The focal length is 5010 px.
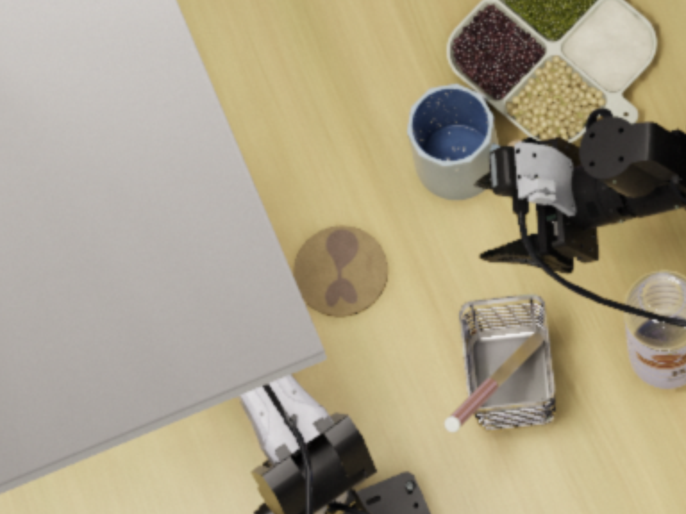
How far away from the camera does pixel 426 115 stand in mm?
4763

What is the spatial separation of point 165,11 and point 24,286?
0.205m

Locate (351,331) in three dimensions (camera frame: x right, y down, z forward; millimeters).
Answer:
(8, 71, 4774)

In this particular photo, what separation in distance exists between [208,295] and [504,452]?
1.555 metres

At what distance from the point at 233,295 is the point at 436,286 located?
1594 millimetres

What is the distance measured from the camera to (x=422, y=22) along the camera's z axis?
4.863 meters

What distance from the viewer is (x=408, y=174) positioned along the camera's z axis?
4817 millimetres

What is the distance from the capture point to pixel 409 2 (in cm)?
487.0

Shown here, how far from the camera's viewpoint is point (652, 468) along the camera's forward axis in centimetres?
470.7

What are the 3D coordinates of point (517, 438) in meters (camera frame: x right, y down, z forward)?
(0.164, 0.171, 4.727)

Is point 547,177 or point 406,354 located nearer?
point 547,177

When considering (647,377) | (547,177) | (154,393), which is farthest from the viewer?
(647,377)

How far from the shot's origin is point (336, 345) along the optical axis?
15.652ft

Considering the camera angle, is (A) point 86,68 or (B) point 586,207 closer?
(A) point 86,68

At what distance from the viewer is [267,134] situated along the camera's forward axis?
4.841 metres

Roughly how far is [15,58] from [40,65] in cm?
1.7

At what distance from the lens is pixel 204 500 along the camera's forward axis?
473.6 centimetres
